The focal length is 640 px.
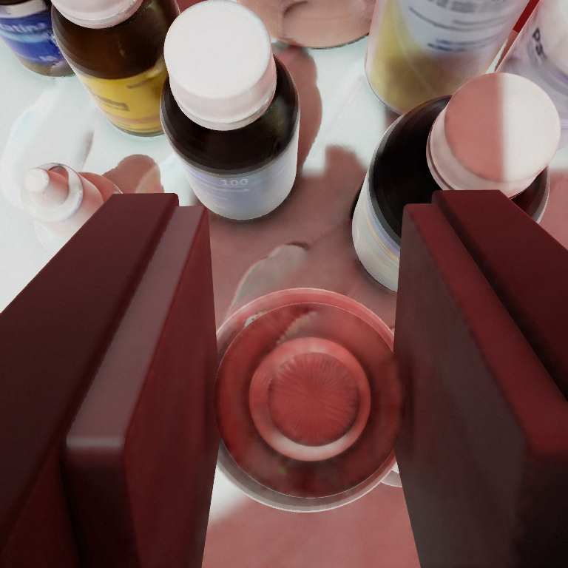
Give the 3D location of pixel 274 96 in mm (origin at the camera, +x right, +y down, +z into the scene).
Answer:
(-3, -52, 178)

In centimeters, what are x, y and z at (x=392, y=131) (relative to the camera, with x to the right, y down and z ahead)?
(3.0, -4.3, 17.9)

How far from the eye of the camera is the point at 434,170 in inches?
6.20

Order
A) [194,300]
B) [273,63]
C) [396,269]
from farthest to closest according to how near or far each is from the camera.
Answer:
1. [396,269]
2. [273,63]
3. [194,300]

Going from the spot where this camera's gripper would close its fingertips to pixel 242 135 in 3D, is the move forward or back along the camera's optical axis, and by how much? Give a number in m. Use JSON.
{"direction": "forward", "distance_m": 0.109}

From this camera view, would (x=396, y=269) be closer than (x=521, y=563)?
No

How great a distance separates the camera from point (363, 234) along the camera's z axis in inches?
8.29

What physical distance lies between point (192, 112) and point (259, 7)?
0.292 ft

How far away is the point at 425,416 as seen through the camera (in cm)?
5.3

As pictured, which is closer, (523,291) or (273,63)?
(523,291)

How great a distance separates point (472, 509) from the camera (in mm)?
39

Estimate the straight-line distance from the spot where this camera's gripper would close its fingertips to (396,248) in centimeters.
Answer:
12.1

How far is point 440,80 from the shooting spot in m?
0.21

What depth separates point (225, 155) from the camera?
18.0 centimetres

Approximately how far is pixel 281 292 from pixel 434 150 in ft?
0.28

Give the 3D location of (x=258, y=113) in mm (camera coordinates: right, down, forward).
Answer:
(-7, -45, 170)

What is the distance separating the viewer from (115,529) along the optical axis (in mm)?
32

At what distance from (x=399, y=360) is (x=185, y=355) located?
0.084ft

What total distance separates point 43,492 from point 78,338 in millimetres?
11

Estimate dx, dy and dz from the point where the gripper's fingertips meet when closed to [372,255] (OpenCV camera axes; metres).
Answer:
(0.027, -0.014, 0.145)

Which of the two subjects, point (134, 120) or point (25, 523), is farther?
point (134, 120)

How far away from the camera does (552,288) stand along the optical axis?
42 millimetres

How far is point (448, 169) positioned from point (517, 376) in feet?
0.41

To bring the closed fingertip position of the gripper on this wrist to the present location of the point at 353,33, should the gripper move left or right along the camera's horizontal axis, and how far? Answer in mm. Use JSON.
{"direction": "right", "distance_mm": 24}

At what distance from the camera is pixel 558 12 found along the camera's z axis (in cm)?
17.8

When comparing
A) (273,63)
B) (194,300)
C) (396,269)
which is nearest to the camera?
(194,300)

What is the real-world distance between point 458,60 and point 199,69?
0.09 m
